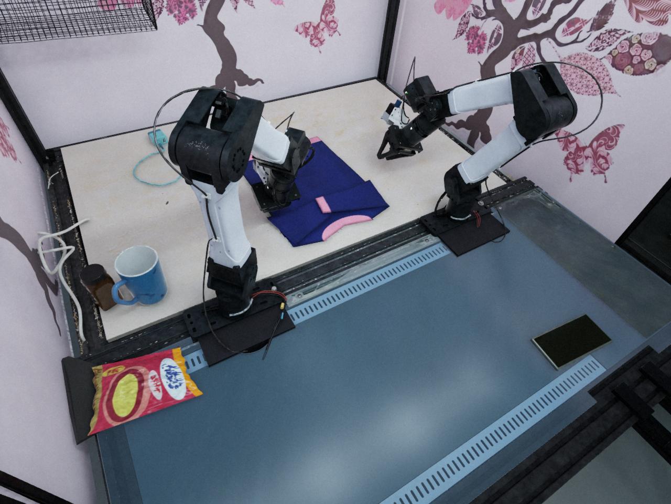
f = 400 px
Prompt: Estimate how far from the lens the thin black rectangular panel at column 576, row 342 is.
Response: 82.8 centimetres

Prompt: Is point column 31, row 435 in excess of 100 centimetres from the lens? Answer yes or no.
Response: no

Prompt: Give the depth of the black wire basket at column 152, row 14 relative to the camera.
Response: 96.3 centimetres

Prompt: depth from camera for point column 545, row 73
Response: 76.2 centimetres

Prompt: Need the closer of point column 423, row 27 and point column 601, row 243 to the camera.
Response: point column 601, row 243

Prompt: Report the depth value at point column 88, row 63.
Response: 110.6 centimetres

